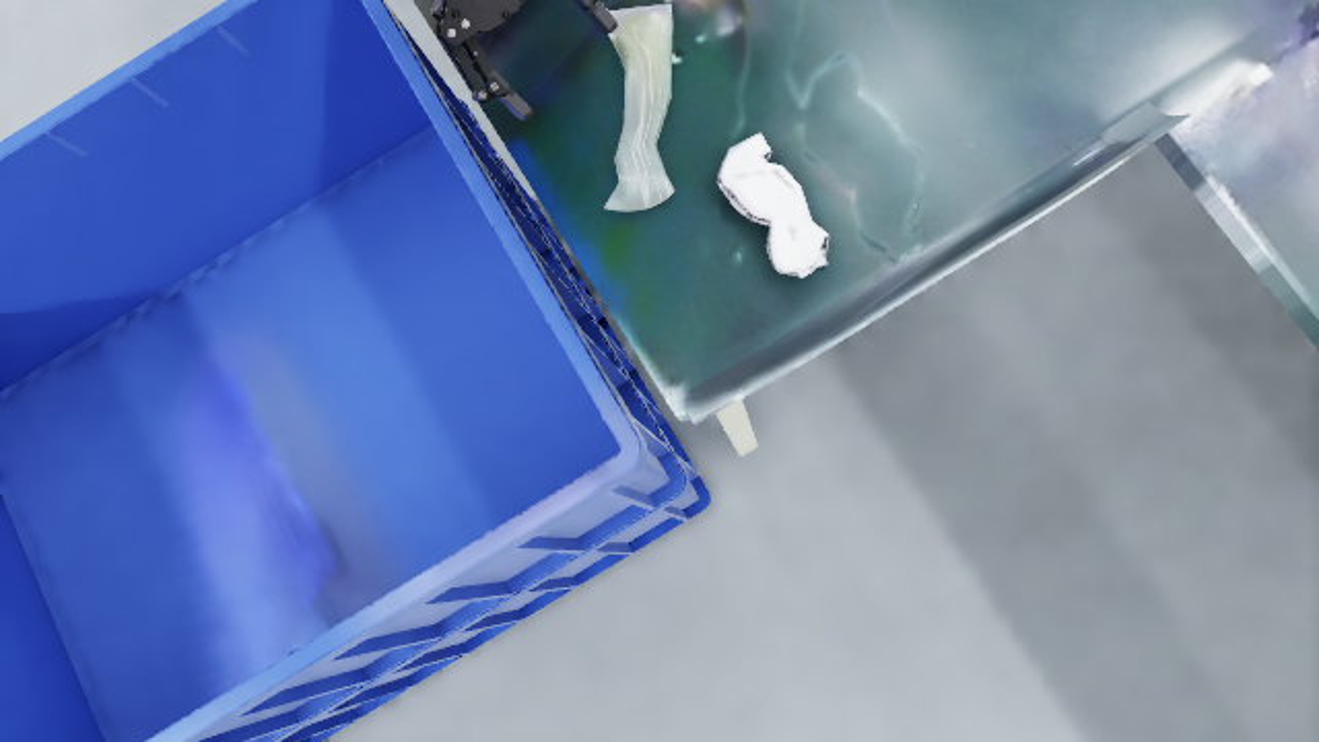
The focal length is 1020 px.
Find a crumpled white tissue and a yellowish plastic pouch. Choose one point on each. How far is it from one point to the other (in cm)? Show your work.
Crumpled white tissue: at (753, 170), depth ~ 74.2 cm
Yellowish plastic pouch: at (644, 172), depth ~ 76.1 cm
Difference in the image plane ~ 7.9 cm
Depth difference = 76.1 - 74.2 = 1.9 cm
Straight-line distance = sqrt(difference in the image plane**2 + depth difference**2) = sqrt(7.9**2 + 1.9**2) = 8.1 cm
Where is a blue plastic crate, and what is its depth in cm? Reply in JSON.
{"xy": [674, 514], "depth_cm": 129.6}
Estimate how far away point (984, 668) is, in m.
1.38
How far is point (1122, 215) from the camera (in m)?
1.46
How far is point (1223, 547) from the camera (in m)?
1.37
